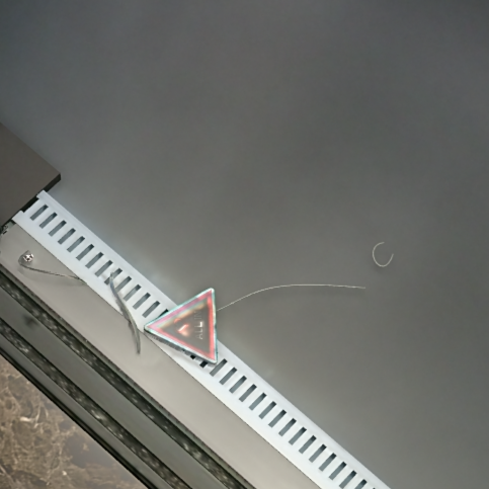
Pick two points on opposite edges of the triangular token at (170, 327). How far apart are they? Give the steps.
Actual span ≈ 6.0 cm
Edges: (143, 329), (215, 326)
Apparent span = √((215 − 143)² + (329 − 326)²) = 72 px
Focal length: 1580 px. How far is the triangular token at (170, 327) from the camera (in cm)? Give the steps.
Depth = focal length × actual span / apparent span = 1580 × 6.0 / 72 = 131.7 cm
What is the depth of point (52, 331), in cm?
132.0
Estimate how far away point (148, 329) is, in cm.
131.7
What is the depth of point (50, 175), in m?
1.370
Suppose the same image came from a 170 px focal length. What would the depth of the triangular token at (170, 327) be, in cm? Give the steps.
Depth = focal length × actual span / apparent span = 170 × 6.0 / 72 = 14.2 cm
